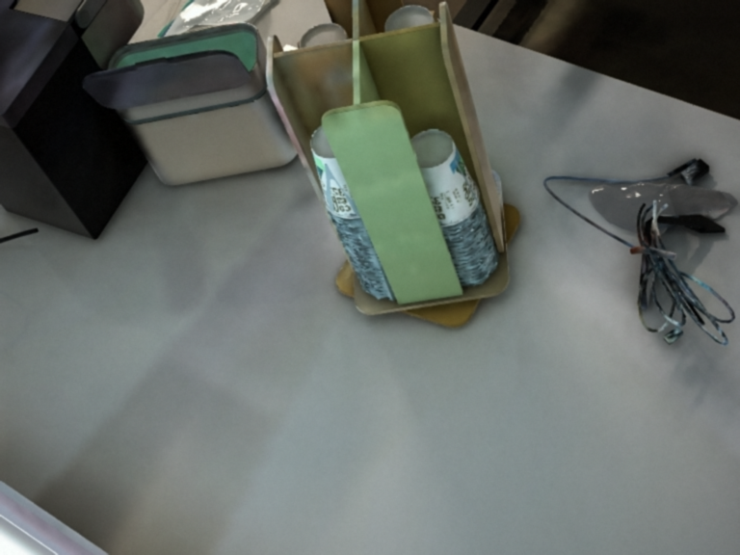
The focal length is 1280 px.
From the camera, how far is the container @ (217, 115)? In feet, please.
Answer:
6.4 ft
I'm checking: the spot at (19, 104) further than 11 ft from the camera? Answer yes or no.
Answer:
No
Say whether the spot at (434, 216) sits closer to the lens than the spot at (669, 18) does. Answer yes or no.
Answer:
Yes
Tell me how far into the scene the spot at (342, 280) sits, measured from the camera. In feet, please.
Answer:
6.3 ft
Could you estimate how far the spot at (3, 128) is from the camera? In feet, please.
Answer:
6.1 ft
If I'm looking through this camera, how far away is the spot at (453, 134)? In feet, please.
Answer:
5.5 ft
Tell me the distance from the viewpoint to the spot at (492, 208). In feet, please.
Answer:
5.8 ft
